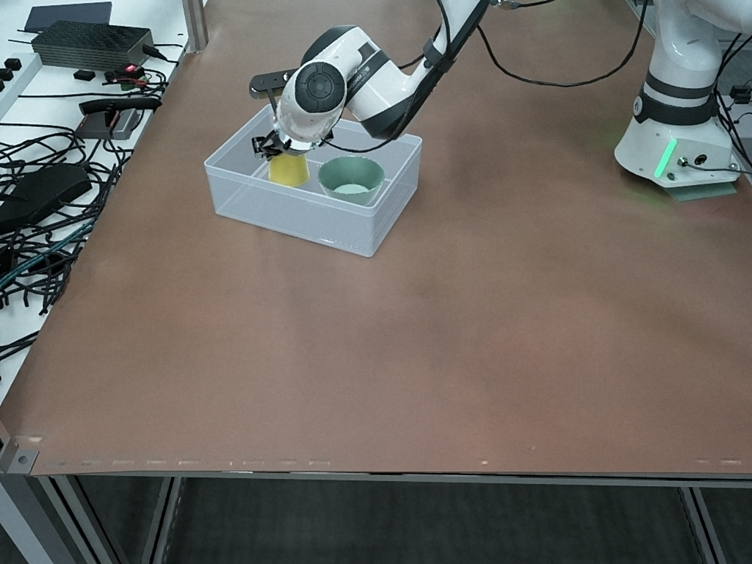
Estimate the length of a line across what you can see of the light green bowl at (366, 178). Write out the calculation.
Actual span ≈ 12.2 cm
Edges: (318, 169), (381, 186)
Apparent span = √((381 − 318)² + (186 − 169)²) = 65 px
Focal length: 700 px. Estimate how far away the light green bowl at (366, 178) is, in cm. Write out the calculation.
Depth = focal length × actual span / apparent span = 700 × 12.2 / 65 = 131.4 cm
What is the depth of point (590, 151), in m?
1.412
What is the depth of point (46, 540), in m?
1.107
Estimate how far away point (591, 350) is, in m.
1.016
